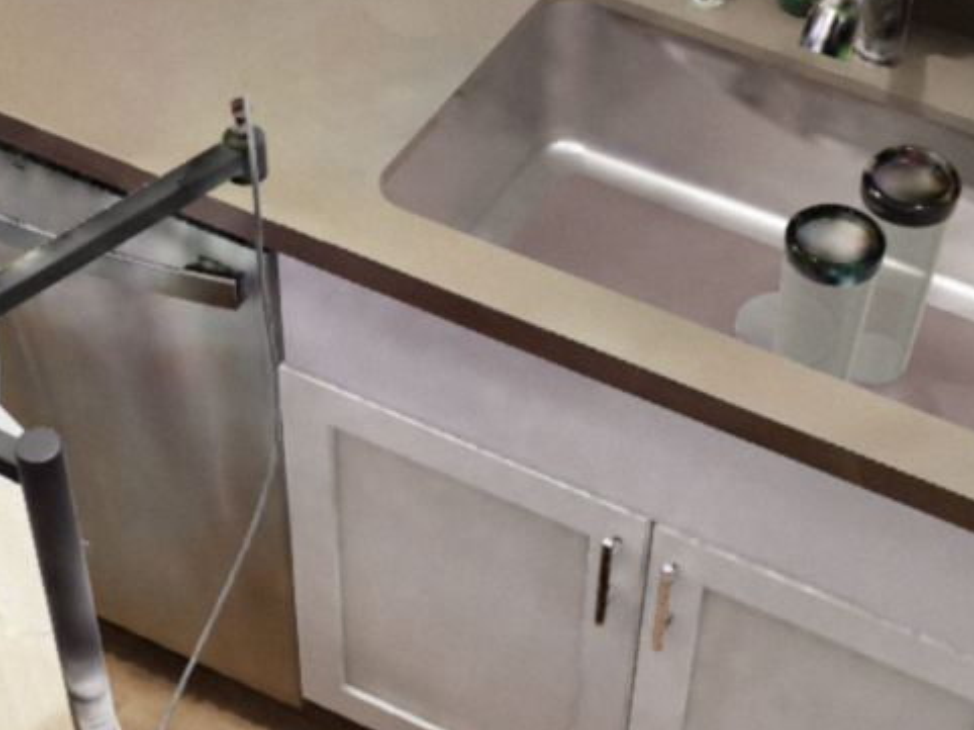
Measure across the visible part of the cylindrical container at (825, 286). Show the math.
Physical size: about 8.8 cm
Edges: (782, 274), (870, 300)
Apparent size = sqrt((870 - 782)^2 + (300 - 274)^2) = 92 px
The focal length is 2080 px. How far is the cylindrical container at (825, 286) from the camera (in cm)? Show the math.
Distance from the camera = focal length * physical size / apparent size = 2080 * 8.8 / 92 = 199.0 cm
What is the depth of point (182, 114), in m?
2.067
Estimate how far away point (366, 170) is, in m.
2.023
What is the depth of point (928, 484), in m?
1.783
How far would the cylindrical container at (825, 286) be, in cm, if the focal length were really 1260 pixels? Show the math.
Distance from the camera = focal length * physical size / apparent size = 1260 * 8.8 / 92 = 120.5 cm
